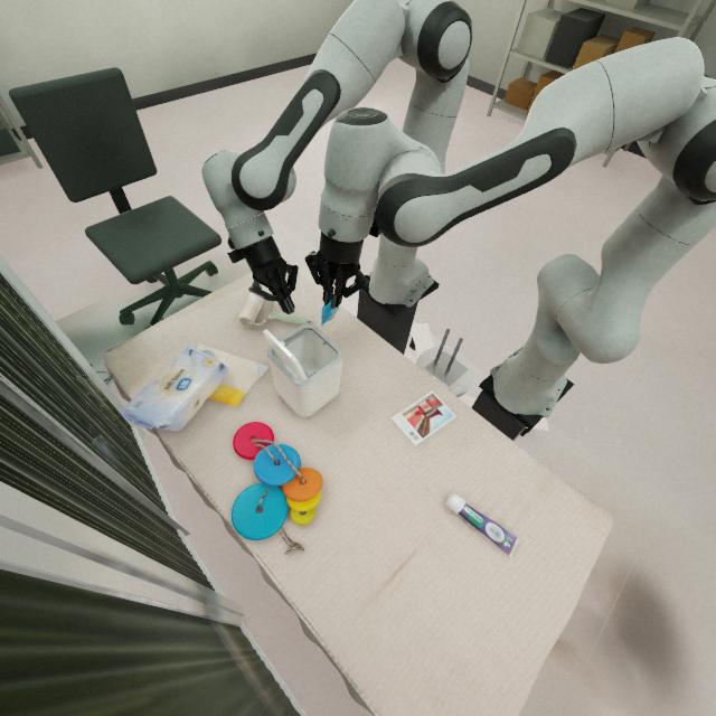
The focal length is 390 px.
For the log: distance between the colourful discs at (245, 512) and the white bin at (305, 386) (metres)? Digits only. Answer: 0.294
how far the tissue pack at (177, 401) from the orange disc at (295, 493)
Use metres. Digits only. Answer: 0.349
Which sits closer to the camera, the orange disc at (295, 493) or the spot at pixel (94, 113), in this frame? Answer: orange disc at (295, 493)
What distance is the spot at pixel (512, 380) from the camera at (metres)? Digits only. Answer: 0.981
